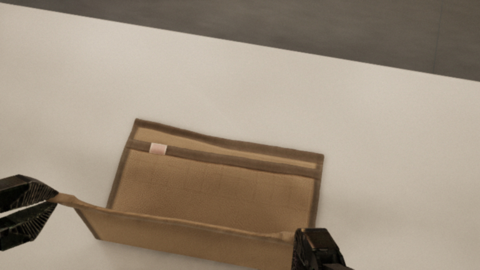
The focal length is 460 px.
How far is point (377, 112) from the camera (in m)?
0.769
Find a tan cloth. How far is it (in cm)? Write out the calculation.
Pixel: (244, 208)
Edge pixels: (173, 253), (196, 132)
Apparent size = sqrt((196 - 173)^2 + (253 - 132)^2) = 123 px
Real size: about 20.2 cm
Depth = focal length * real size / apparent size = 460 * 20.2 / 123 = 75.5 cm
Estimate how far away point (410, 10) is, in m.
1.759
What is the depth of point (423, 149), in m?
0.741
